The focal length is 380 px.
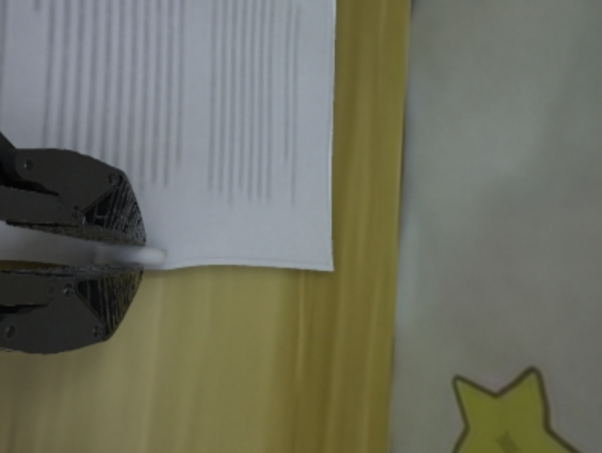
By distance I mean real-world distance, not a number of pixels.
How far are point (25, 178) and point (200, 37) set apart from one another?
0.160 metres

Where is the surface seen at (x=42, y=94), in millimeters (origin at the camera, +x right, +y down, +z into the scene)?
(-125, -63, 179)

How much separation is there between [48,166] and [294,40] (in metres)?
0.200

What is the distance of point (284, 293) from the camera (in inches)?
9.94

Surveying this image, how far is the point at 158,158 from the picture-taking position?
0.678 feet

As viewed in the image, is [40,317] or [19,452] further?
[19,452]

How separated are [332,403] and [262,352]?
0.069 m

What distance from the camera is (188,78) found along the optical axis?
22.0 centimetres

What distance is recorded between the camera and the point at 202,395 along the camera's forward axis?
21.8cm

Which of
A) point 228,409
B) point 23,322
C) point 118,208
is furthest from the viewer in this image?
point 228,409

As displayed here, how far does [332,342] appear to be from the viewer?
27.0cm

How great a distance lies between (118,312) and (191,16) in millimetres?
173

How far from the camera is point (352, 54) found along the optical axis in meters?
0.300

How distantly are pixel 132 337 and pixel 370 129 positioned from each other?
22.4 cm

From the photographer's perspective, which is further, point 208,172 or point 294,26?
point 294,26

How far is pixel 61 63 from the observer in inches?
7.28

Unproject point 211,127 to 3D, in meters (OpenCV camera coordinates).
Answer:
(-0.053, -0.058, 0.225)

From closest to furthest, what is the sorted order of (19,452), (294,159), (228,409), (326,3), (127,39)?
(19,452) < (127,39) < (228,409) < (294,159) < (326,3)

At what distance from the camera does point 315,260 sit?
10.17 inches

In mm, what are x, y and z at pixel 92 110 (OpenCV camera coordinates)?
(-106, -59, 191)

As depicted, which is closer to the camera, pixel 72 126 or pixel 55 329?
pixel 55 329

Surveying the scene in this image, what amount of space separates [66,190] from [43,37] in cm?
11.5

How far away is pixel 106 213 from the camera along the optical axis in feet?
0.458
